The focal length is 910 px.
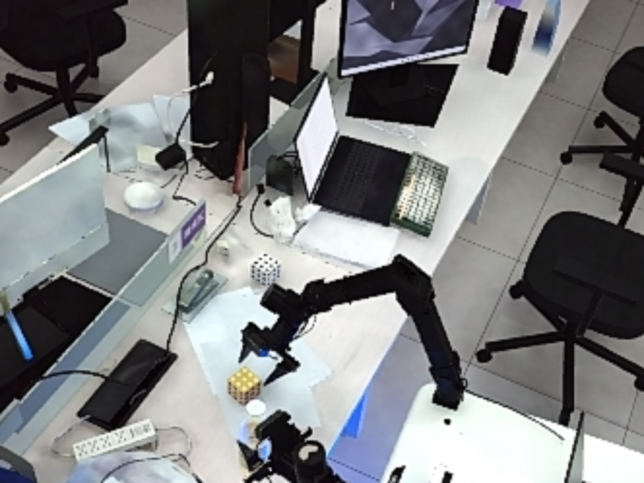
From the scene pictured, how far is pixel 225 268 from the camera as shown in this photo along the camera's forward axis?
2510 mm

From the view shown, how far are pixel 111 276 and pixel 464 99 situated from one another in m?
1.40

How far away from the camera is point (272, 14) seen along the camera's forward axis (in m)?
2.74

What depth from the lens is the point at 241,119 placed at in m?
2.73

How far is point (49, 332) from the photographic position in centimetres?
229.3

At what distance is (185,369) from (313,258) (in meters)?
0.51

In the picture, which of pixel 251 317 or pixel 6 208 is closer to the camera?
pixel 6 208

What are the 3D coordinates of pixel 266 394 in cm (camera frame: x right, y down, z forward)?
(-13.4, 37.4, 222.4)

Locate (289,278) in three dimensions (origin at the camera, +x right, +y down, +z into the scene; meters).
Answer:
(-0.086, 0.101, 2.504)

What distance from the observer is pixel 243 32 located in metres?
2.55

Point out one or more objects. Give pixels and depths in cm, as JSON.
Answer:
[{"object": "white paper sheet", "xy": [212, 319], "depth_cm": 237.9}]

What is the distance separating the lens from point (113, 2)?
345.4 centimetres

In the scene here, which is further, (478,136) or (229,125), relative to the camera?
(478,136)

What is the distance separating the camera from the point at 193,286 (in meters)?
2.39

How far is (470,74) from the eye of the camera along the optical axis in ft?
10.74

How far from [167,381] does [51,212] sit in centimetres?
48.3

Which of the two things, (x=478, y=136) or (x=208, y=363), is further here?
(x=478, y=136)

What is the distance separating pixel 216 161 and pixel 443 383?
1.06 meters
